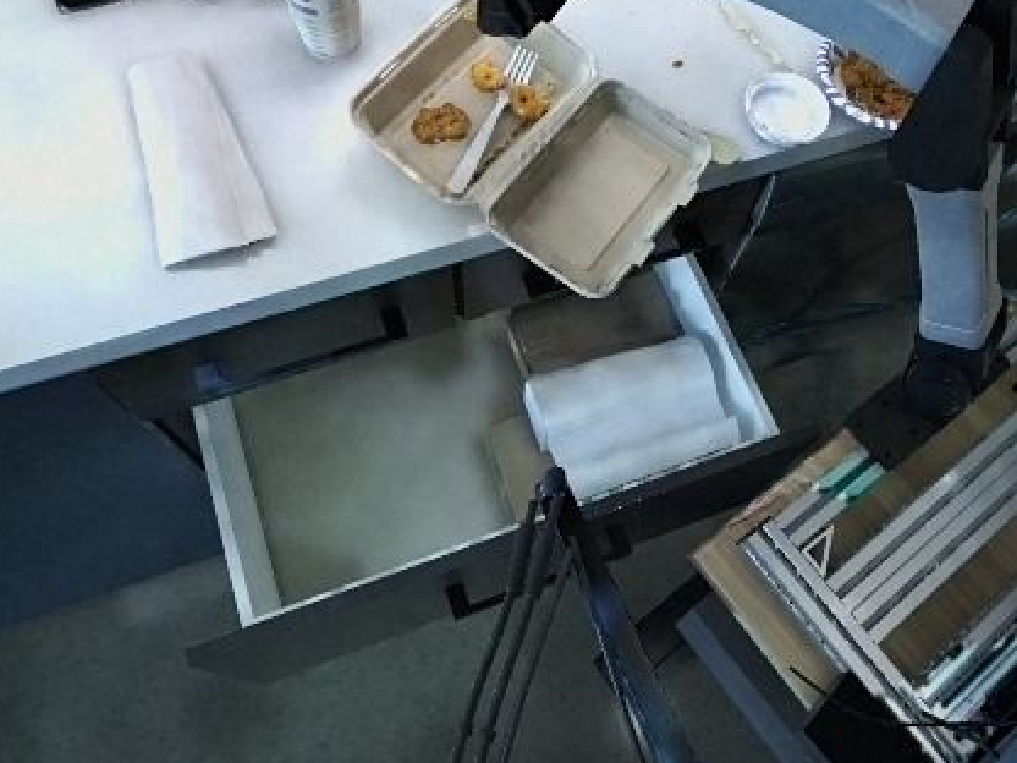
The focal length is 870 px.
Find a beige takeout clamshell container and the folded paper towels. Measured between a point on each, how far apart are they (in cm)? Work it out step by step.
Beige takeout clamshell container: pixel (602, 211), depth ≈ 87.8 cm
Folded paper towels: pixel (184, 128), depth ≈ 85.9 cm
Difference across the image ≈ 42.0 cm
Depth difference = 87.8 - 85.9 = 1.9 cm
Straight-line distance = √(difference across the image² + depth difference²) = √(42.0² + 1.9²) = 42.0 cm
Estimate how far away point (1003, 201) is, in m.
1.319
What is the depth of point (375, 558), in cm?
115.6
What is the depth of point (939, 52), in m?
0.570
